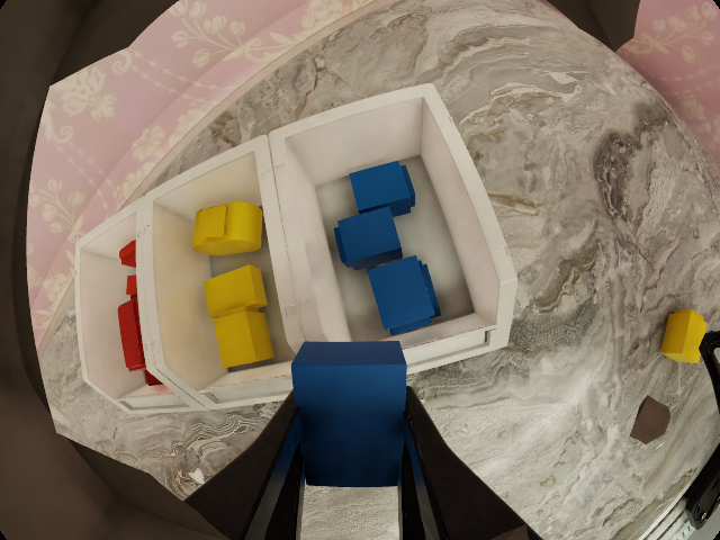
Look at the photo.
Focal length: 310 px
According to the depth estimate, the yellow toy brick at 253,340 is two hundred sixteen millimetres from the camera.
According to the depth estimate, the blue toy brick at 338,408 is eighty-two millimetres from the camera.
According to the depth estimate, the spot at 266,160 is one hundred eighty-six millimetres from the camera.
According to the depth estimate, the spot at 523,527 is ten millimetres from the camera.
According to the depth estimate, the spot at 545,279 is two hundred eighteen millimetres from the camera.
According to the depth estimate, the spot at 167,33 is two hundred three millimetres from the camera.
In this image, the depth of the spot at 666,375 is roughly one hundred seventy-five millimetres.
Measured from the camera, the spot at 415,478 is sixty millimetres away.
